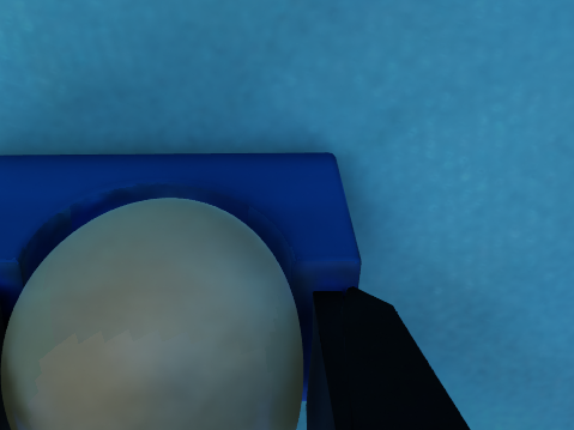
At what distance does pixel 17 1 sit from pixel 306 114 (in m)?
0.050

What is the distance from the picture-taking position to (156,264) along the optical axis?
0.345 feet

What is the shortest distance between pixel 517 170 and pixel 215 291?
7.2cm

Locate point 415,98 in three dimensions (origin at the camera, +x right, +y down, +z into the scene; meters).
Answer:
(0.021, -0.019, 0.146)

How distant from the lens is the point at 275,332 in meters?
0.111

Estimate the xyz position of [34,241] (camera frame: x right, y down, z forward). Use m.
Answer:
(-0.037, 0.004, 0.128)

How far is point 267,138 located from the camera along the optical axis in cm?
14.8

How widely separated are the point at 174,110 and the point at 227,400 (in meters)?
0.055

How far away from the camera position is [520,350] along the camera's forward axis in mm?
183

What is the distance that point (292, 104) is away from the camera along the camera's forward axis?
14.5 centimetres

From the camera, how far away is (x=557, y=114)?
151mm

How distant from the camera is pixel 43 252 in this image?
0.132m

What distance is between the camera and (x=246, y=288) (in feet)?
0.355

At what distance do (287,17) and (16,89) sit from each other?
45 mm

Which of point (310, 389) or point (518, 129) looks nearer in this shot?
point (310, 389)

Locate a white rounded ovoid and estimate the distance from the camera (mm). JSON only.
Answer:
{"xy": [179, 388], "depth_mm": 103}
